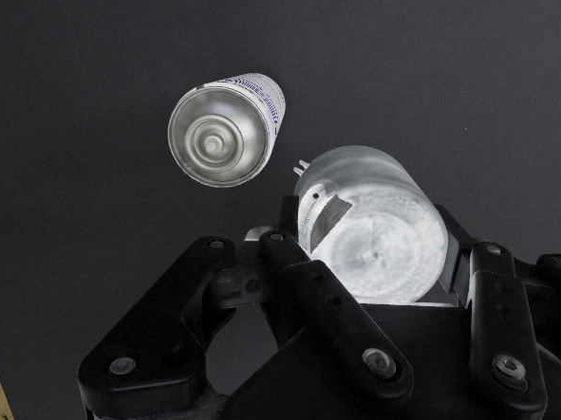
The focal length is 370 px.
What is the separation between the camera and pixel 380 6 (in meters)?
0.318

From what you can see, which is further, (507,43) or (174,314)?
(507,43)

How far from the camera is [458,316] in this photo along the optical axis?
0.300 feet

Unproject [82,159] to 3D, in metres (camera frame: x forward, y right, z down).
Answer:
(0.392, -0.207, -0.054)

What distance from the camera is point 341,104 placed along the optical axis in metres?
0.354

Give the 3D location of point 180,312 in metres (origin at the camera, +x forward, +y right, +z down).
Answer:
(0.088, -0.023, 0.024)

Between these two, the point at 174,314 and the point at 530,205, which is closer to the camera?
the point at 174,314

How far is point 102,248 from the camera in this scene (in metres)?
0.432

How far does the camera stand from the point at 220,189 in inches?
15.57

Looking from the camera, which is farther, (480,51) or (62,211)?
(62,211)

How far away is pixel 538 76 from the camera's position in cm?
33.2

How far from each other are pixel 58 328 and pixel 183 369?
0.495 meters

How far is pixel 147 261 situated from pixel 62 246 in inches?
3.86

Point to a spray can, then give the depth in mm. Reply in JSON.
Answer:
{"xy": [248, 118], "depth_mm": 195}

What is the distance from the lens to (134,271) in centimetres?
44.2

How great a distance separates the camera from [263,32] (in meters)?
0.333

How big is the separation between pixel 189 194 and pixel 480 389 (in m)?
0.362

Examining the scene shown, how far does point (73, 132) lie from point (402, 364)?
40.4cm
